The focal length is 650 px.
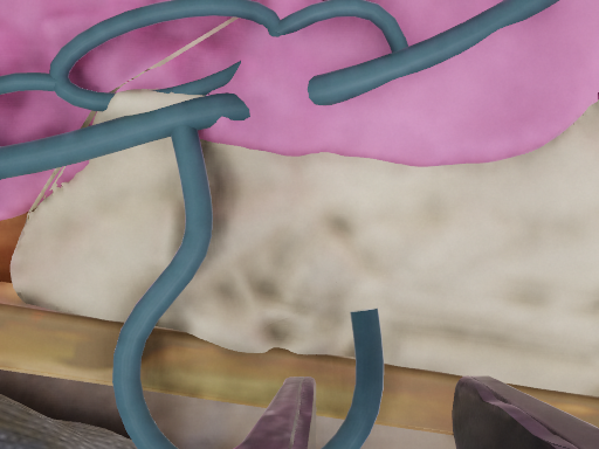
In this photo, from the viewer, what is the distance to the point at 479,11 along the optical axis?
14.6 cm

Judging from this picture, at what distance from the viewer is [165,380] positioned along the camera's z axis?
0.516 ft

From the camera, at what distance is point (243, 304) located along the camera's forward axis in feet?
0.530

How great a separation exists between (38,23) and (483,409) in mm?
133

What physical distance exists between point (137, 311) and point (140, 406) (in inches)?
0.80

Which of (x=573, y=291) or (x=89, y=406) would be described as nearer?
(x=573, y=291)

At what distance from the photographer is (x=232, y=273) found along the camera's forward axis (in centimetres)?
16.0

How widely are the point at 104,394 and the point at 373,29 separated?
14.3cm

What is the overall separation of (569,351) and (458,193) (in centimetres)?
5.6

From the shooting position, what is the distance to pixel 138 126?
0.144 m

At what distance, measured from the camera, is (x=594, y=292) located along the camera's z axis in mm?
166

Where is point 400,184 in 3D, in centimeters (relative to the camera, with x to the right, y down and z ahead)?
(2.4, -1.0, 15.5)

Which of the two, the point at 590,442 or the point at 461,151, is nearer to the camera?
the point at 590,442

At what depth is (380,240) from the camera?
0.161 m

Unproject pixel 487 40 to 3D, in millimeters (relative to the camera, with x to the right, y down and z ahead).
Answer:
(41, -41, 144)

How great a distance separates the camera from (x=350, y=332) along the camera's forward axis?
0.169 m

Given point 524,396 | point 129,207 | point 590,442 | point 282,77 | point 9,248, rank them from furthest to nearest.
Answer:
point 9,248, point 129,207, point 282,77, point 524,396, point 590,442
